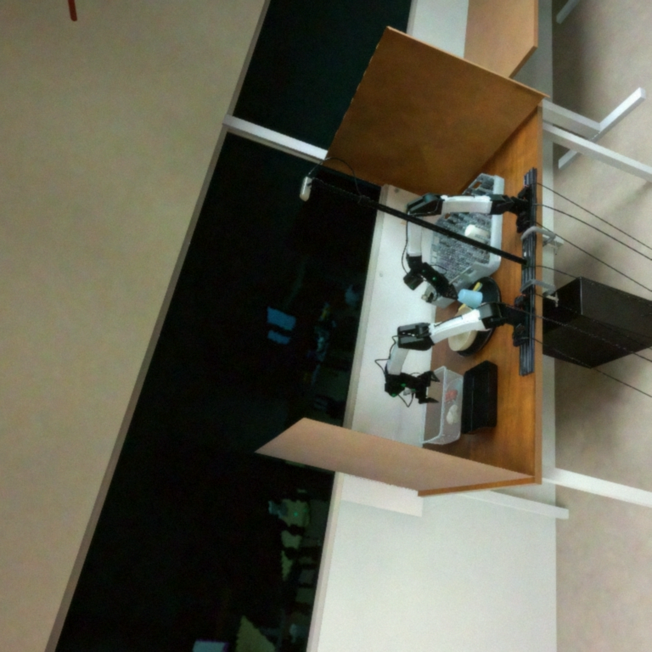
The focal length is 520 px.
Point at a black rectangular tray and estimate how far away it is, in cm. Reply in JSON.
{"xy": [475, 393], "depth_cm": 210.5}
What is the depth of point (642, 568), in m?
2.01
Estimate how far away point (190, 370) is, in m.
2.28
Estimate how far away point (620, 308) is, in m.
2.19
